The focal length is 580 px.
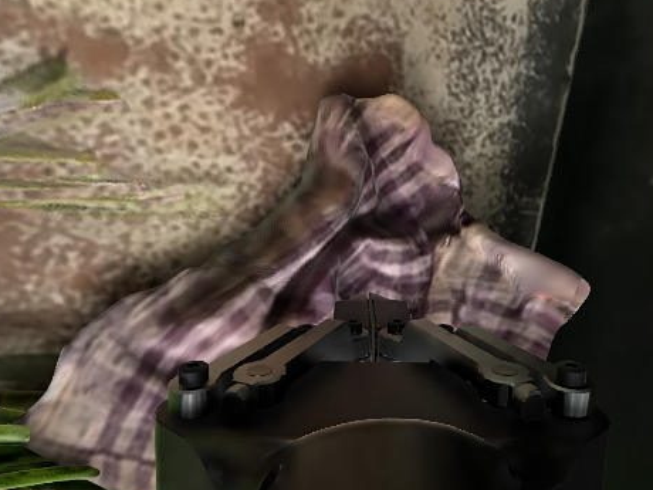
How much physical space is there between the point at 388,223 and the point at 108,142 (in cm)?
12.2

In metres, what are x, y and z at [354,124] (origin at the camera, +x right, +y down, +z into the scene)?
(0.012, -0.050, 0.241)

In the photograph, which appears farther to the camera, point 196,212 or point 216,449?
point 196,212

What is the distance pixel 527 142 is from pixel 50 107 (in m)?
0.218

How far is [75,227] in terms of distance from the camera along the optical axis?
22.5 centimetres

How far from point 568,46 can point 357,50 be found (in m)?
0.123

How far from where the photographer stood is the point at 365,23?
0.250 m

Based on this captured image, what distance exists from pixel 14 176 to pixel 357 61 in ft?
0.461

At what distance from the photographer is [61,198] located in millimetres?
221

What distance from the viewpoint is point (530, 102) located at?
290 millimetres

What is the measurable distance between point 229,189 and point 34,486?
12.6 centimetres

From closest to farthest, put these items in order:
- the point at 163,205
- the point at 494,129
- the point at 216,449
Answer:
the point at 216,449 → the point at 163,205 → the point at 494,129

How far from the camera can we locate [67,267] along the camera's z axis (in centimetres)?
22.7

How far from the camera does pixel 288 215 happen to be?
0.242 meters

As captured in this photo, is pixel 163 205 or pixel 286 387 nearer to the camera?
pixel 286 387

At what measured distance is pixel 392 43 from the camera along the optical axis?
0.840 feet

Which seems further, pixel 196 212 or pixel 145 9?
pixel 196 212

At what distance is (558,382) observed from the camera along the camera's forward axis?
118 millimetres

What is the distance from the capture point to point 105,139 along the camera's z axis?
22.2 cm

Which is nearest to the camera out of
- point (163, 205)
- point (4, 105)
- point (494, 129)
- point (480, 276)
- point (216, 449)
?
point (216, 449)

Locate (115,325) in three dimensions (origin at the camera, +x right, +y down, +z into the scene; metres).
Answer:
(-0.076, 0.029, 0.221)

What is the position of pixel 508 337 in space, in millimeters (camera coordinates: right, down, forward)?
(79, 40, 251)

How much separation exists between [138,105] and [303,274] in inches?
3.54
